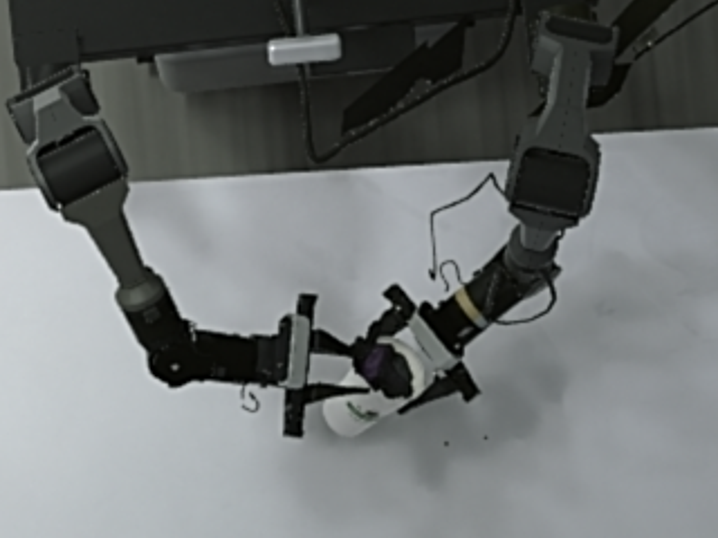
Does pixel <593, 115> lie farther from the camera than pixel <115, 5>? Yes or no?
Yes.

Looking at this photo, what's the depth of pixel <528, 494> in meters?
Approx. 4.47 meters.

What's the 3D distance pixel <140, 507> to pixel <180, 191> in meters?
Approx. 0.38 meters.

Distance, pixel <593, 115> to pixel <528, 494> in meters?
Approx. 0.95 meters.

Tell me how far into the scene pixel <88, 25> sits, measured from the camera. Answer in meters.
Approx. 4.52 meters.

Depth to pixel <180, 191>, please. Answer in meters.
Approx. 4.52 meters.

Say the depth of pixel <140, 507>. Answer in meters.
Approx. 4.47 meters.

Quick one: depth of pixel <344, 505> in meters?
Approx. 4.47 meters.

